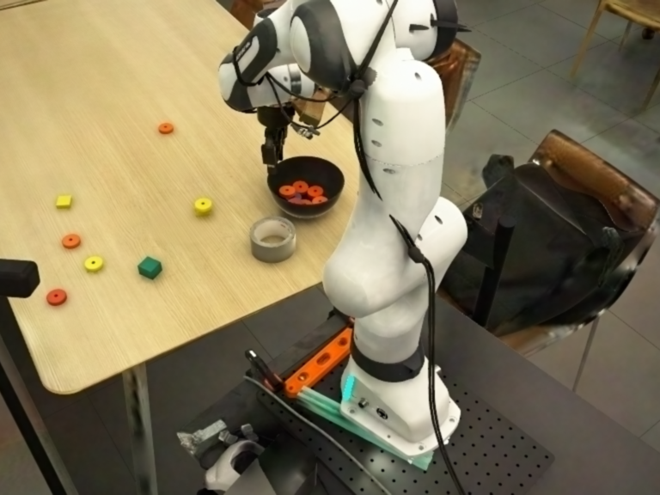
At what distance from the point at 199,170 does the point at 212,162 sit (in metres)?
0.04

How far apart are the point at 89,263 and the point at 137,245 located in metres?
0.10

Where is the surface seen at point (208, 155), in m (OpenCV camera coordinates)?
(-0.297, -0.226, 1.690)

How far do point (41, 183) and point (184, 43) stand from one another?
2.313ft

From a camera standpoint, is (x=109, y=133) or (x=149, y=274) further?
(x=109, y=133)

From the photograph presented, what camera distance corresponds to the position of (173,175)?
64.18 inches

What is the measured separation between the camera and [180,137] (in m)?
1.74

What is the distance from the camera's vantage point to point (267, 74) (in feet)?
3.81

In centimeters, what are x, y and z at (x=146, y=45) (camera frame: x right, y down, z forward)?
(-54.7, -60.3, 206.0)

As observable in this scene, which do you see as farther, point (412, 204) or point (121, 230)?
point (121, 230)

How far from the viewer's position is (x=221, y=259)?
1.44 meters

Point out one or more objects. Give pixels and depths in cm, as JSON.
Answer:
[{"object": "black bowl", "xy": [321, 167], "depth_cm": 159.6}]

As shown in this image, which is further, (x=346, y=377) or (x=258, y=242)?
(x=258, y=242)

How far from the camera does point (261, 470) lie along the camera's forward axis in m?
1.10

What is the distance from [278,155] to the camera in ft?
4.75

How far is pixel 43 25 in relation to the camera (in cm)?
212.9

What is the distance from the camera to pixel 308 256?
1.46m

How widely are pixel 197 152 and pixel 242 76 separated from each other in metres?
0.59
